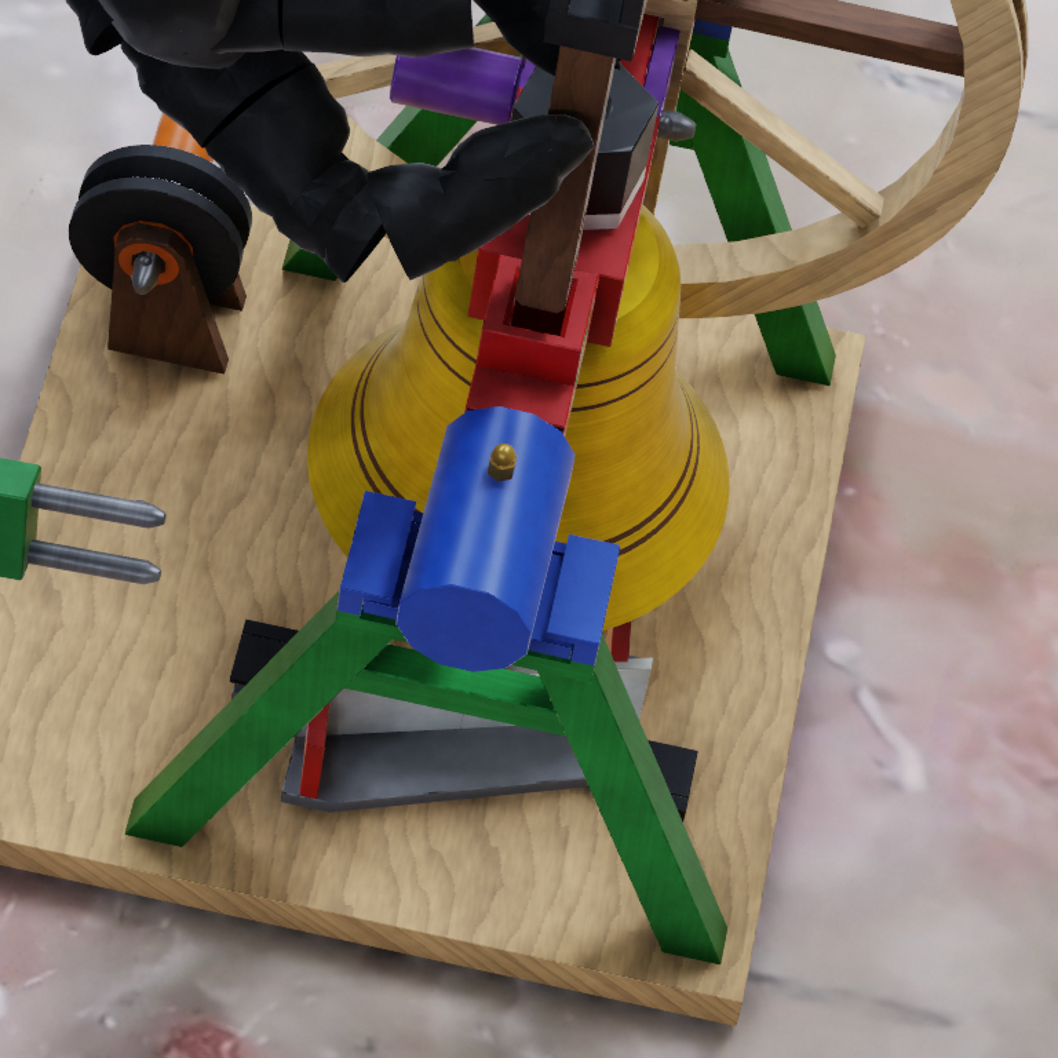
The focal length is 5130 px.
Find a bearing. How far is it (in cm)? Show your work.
Location: (460, 565)
Edges: (467, 670), (470, 410)
Size in the image = √((470 − 467)² + (670 − 410)²) = 260 px
Physical size ≈ 5.2 cm
Depth = focal length × physical size ÷ size in the image = 5130 × 5.2 ÷ 260 = 102.6 cm
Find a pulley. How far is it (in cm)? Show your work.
Location: (203, 212)
Edges: (74, 209), (250, 231)
Size in the image = √((250 − 74)² + (231 − 209)²) = 177 px
Physical size ≈ 4.1 cm
Depth = focal length × physical size ÷ size in the image = 5130 × 4.1 ÷ 177 = 118.8 cm
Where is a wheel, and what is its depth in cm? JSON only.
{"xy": [996, 79], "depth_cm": 106.8}
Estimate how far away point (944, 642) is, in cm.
117.6
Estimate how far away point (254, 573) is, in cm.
115.5
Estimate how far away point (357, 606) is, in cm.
100.9
